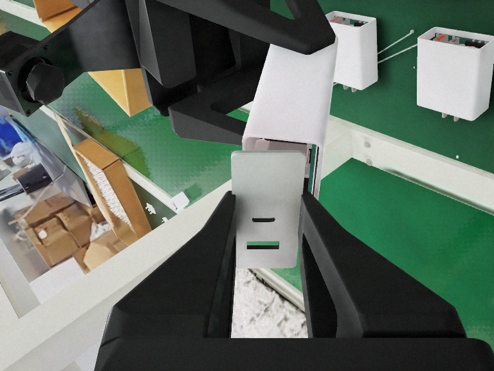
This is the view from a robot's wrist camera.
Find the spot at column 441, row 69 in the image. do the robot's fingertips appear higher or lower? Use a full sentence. In the image, the robot's fingertips appear lower than the spot at column 441, row 69.
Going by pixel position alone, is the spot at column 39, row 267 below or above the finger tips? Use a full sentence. In the shot, the spot at column 39, row 267 is below the finger tips.
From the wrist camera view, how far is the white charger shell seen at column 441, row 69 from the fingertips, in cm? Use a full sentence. The white charger shell seen at column 441, row 69 sits 28 cm from the gripper's fingertips.
